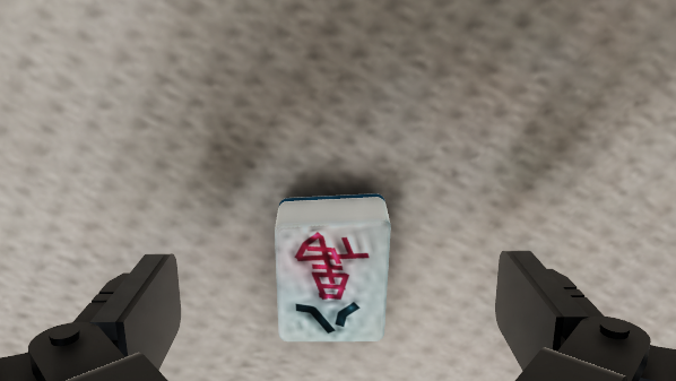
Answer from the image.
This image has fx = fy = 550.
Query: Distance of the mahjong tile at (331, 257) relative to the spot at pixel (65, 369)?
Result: 3.3 in.
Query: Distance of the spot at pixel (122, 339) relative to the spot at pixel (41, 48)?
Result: 3.7 in.
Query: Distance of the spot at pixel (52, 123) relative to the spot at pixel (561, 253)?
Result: 6.7 in.
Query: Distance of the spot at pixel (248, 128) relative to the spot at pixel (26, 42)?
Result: 2.6 in.
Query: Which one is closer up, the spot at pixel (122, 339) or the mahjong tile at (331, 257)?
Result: The spot at pixel (122, 339).
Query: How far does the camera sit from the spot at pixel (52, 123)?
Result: 6.5 in.
